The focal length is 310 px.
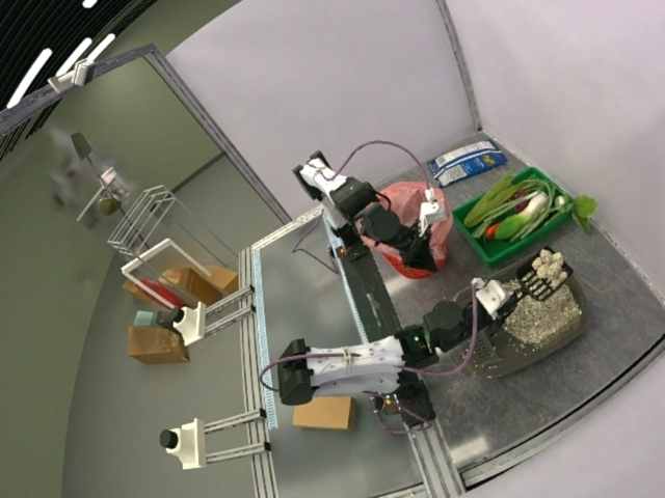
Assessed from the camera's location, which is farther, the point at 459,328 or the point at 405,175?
the point at 405,175

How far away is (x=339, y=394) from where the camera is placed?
2.791 ft

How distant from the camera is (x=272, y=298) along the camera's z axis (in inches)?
48.10

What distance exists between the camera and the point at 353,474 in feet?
2.230

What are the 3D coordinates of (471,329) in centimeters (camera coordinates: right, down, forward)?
(26.7, 15.5, 54.9)

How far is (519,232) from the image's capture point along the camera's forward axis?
2.600 ft

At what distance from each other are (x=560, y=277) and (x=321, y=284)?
80.1 cm

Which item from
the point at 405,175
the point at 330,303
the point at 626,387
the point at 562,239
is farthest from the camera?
the point at 405,175

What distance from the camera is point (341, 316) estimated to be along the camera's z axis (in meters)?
1.018

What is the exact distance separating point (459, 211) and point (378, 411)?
0.672 m

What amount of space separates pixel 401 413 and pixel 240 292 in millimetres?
843

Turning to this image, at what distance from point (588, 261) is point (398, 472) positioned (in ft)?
2.567

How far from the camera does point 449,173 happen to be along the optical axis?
114.2cm

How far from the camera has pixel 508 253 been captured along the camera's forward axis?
2.622 feet

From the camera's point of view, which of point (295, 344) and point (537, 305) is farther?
point (537, 305)

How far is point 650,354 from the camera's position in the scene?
1.576 feet

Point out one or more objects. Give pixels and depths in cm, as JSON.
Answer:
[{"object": "black litter scoop", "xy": [527, 265], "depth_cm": 62.3}, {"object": "blue bag", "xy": [477, 162], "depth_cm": 109.6}, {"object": "carton", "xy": [337, 414], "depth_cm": 77.0}, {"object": "green leaf sprig", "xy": [583, 203], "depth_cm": 69.7}, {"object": "long green vegetable", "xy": [494, 194], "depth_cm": 89.4}]

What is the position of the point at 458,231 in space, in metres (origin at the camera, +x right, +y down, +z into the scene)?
(0.424, -0.058, 0.995)
